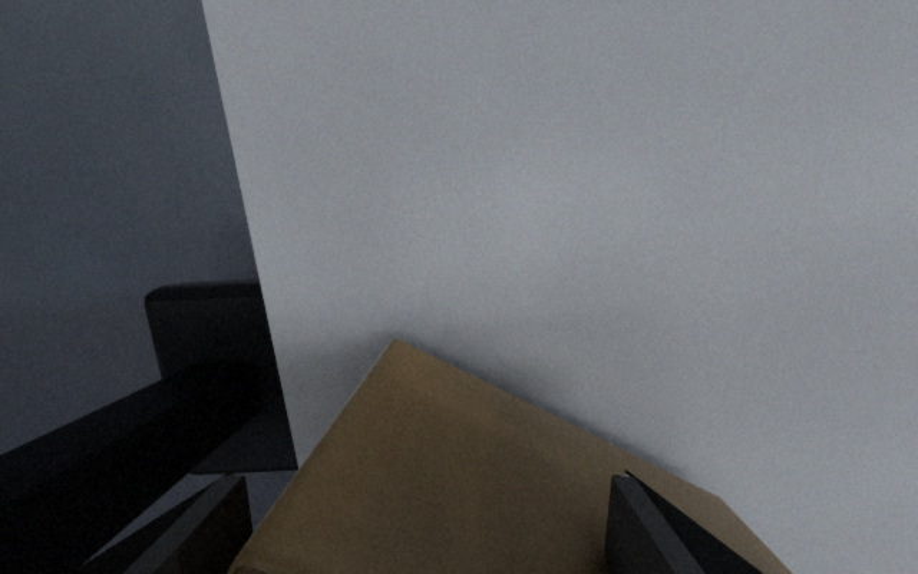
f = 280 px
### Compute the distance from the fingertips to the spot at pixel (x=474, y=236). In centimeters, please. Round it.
about 11 centimeters

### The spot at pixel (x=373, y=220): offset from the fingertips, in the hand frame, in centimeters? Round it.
4 centimeters to the left, then 9 centimeters up, then 7 centimeters forward

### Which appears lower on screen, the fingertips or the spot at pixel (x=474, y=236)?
the fingertips

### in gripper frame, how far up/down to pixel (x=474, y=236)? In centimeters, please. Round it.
8 centimeters up

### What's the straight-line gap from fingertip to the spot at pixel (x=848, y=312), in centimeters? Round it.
about 26 centimeters

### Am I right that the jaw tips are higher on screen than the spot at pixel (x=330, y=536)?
yes

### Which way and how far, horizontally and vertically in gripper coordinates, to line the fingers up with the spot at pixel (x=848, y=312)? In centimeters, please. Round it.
25 centimeters to the right, then 4 centimeters up

